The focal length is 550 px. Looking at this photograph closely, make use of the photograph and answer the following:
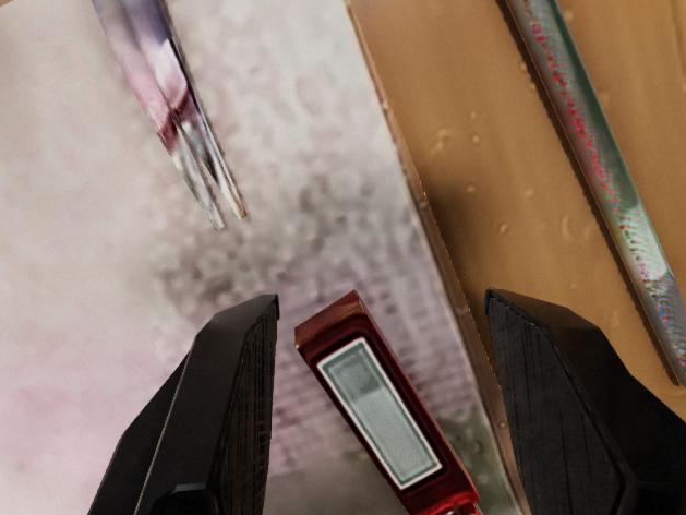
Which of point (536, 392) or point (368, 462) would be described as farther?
point (368, 462)

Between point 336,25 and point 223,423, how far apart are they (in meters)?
0.091

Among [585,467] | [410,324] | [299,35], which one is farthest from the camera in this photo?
[410,324]

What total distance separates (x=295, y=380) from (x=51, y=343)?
2.46 inches

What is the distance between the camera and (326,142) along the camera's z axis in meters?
0.127

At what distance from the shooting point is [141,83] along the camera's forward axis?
112mm

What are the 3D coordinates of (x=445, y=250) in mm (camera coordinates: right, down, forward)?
(25, -2, 137)

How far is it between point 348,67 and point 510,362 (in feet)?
0.236

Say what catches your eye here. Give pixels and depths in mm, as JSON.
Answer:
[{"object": "long grey rod", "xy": [592, 153], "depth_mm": 126}, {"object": "red rectangular block", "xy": [411, 441], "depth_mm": 141}]

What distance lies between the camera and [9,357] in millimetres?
138

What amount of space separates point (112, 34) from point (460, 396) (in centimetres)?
12.0

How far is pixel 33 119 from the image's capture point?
121mm

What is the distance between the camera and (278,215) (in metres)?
0.132

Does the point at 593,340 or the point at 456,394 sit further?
the point at 456,394

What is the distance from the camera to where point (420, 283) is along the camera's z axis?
14.0cm

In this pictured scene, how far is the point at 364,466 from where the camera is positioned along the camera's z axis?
0.510 feet

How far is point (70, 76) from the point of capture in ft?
0.392

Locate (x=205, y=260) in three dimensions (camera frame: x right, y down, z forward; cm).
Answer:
(-3.3, 0.1, 13.4)
